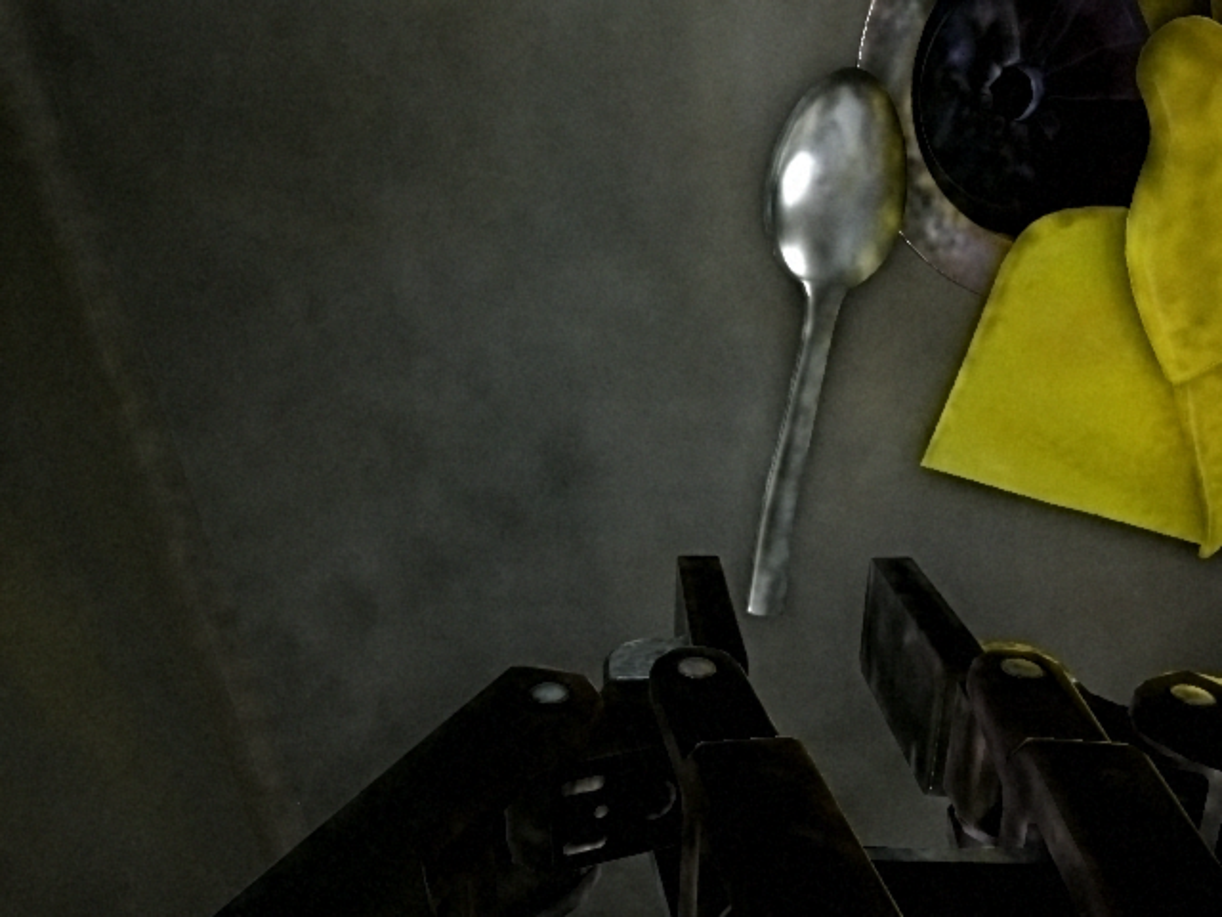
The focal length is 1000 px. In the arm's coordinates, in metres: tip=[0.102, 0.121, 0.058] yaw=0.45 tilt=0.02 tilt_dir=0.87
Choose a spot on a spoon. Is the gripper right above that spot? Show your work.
Spoon: at (856, 190)
Spot straight below the gripper: (707, 428)
Gap right in the image ≈ 0.037 m
Gap up in the image ≈ 0.068 m
Image right, in the arm's axes = (cos(yaw), sin(yaw)) = (cos(0.45), sin(0.45)) = (0.900, 0.435)
Image up, in the arm's axes = (-sin(yaw), cos(yaw)) = (-0.435, 0.900)
Move = gap right · image right + gap up · image up = 0.037 · (0.900, 0.435) + 0.068 · (-0.435, 0.900) = (0.004, 0.077) m
Goal = tip + move = (0.102, 0.121) + (0.004, 0.077) = (0.106, 0.198) m
Distance to move = √(0.004² + 0.077²) = 0.077 m
Lined up (within 0.02 m)? 0.077 ≥ 0.02, so no
